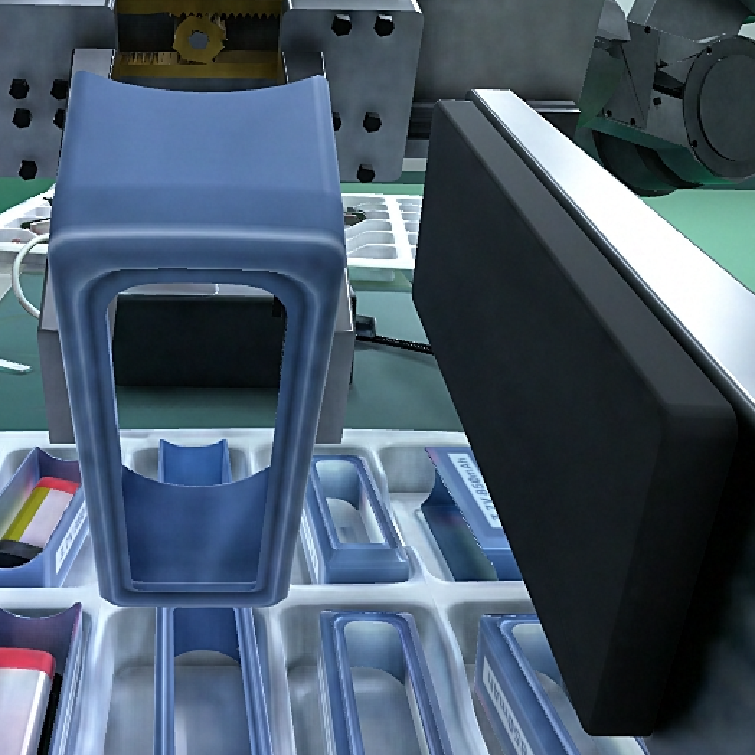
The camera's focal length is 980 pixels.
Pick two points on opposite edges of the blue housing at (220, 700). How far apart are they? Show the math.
True size ~ 2.6 cm
Edge pixels: (154, 700), (264, 700)
Apparent size = 264 - 154 = 110 px
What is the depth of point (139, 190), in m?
0.09
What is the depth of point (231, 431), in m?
0.40
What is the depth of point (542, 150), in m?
0.07
